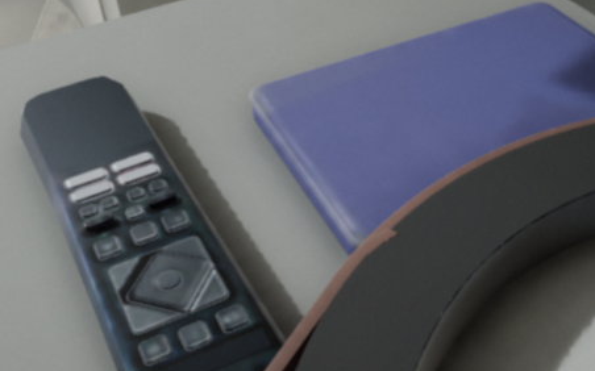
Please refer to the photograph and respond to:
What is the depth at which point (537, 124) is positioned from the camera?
31.2 centimetres

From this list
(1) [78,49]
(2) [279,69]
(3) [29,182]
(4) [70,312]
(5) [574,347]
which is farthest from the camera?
(1) [78,49]

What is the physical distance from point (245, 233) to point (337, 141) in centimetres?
5.2

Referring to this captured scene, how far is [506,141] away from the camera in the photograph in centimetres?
30.5

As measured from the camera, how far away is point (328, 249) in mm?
290

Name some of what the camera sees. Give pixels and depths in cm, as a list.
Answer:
- dark remote control (102, 194): 29.4 cm

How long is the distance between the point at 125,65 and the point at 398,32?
139 millimetres

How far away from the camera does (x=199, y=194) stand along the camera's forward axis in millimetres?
319

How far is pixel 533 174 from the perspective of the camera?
0.835 ft

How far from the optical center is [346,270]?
23.1 centimetres

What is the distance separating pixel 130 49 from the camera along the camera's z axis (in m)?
0.41

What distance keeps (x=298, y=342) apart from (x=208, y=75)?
0.20 meters

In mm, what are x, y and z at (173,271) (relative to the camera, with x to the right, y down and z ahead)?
(-41, 28, 260)

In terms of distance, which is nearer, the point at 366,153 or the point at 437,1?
the point at 366,153

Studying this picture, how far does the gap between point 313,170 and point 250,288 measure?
61mm

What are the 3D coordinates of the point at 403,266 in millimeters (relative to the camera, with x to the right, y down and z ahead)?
(31, 24, 230)

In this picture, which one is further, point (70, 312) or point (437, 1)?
point (437, 1)

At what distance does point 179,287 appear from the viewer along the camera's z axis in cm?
25.5
